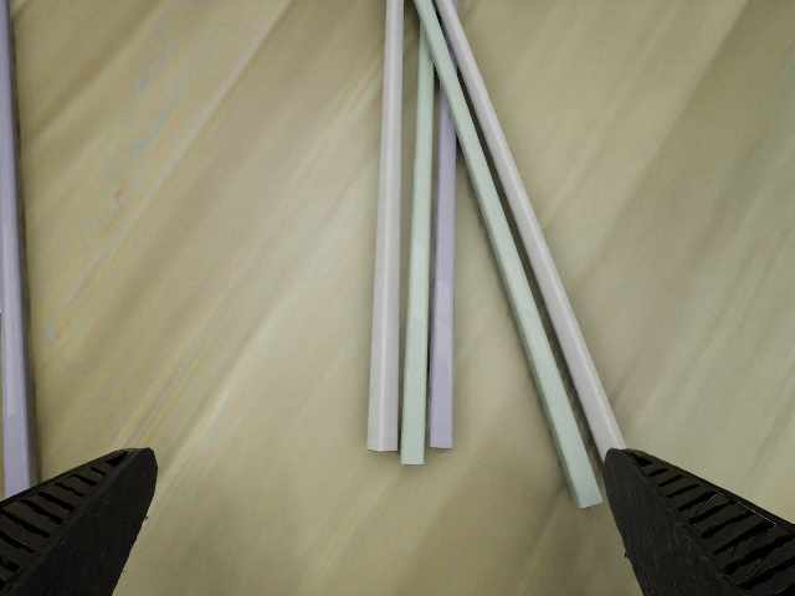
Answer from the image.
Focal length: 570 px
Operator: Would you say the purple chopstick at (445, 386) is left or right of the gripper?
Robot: Looks like right.
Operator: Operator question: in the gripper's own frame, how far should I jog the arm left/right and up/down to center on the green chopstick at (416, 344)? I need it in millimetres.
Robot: The sideways and vertical offset from the gripper's axis to the green chopstick at (416, 344) is 10 millimeters right and 11 millimeters down.
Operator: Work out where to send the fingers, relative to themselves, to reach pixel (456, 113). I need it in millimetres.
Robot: You'd move 23 millimeters right, 55 millimeters up and 86 millimeters forward.
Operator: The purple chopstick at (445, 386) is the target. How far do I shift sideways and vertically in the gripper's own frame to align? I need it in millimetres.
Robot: The in-plane displacement from the gripper axis to the purple chopstick at (445, 386) amounts to 19 millimeters right and 22 millimeters down.
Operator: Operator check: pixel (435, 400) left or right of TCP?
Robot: Pixel (435, 400)? right.
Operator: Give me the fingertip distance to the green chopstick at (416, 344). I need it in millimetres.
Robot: Approximately 49 millimeters.
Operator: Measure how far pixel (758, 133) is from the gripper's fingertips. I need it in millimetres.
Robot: 168 millimeters from the fingertips.
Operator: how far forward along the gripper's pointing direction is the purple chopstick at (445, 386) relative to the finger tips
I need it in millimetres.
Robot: 39 millimeters along the approach axis.
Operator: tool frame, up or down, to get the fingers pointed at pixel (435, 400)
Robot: In gripper coordinates, pointing straight at pixel (435, 400) requires the gripper to move down.
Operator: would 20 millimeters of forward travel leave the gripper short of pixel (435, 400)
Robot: Yes.
